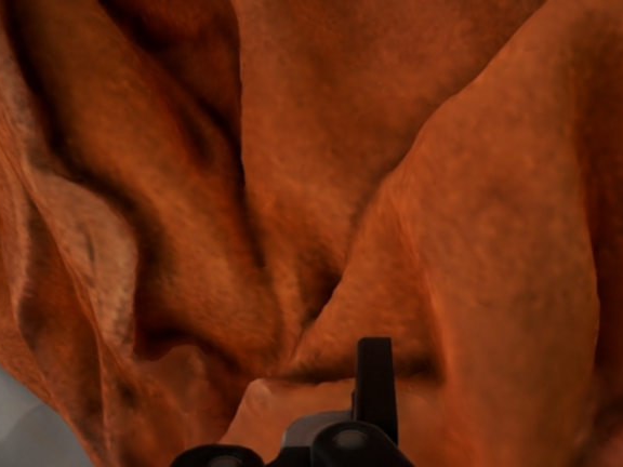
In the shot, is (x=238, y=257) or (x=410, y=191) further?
(x=238, y=257)

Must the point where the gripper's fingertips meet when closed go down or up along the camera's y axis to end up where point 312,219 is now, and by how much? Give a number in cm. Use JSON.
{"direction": "up", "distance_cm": 3.2}

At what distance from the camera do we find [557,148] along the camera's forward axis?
0.16 meters

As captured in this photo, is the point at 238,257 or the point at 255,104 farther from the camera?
the point at 238,257

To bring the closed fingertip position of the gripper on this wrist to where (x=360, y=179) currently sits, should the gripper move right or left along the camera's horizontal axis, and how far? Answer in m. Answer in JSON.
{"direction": "left", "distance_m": 0.034}

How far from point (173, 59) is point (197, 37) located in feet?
0.04

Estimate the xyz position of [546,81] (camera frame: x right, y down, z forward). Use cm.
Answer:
(4.8, -3.1, 15.7)

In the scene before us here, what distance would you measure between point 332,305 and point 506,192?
6.3cm

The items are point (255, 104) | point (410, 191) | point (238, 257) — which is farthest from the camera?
point (238, 257)

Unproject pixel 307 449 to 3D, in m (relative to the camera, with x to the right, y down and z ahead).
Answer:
(-0.001, 0.035, 0.124)

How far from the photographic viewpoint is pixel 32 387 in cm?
35.3

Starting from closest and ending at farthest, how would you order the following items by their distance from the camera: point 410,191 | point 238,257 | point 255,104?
1. point 410,191
2. point 255,104
3. point 238,257

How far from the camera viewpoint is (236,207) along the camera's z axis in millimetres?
222

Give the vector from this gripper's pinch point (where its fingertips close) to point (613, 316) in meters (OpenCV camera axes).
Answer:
(0.028, -0.008, 0.025)

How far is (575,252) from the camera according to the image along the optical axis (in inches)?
6.42

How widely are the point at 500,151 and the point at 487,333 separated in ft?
0.13

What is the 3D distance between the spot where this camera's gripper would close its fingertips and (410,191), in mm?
48

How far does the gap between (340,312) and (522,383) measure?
0.193 ft

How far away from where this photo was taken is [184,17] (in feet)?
0.72

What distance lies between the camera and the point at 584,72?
6.48 inches

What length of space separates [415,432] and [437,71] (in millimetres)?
95

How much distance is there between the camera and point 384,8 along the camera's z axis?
21.6cm

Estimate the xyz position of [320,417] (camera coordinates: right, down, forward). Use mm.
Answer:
(2, 32, 132)

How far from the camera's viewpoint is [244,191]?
0.22 meters

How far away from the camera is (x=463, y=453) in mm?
187
